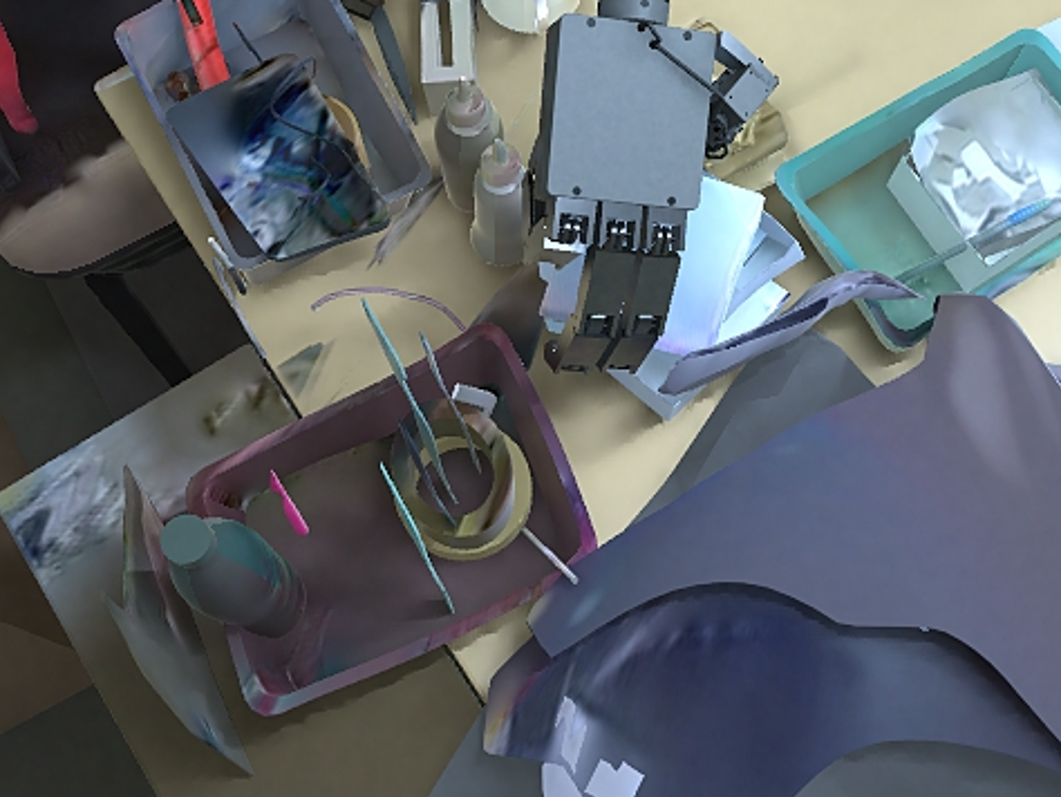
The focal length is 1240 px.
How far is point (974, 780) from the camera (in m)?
0.846
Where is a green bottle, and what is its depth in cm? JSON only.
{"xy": [231, 574], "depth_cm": 76.9}
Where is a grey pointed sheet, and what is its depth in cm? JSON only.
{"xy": [177, 650], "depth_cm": 86.2}
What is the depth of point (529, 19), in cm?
102.6
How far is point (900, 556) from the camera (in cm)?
79.5
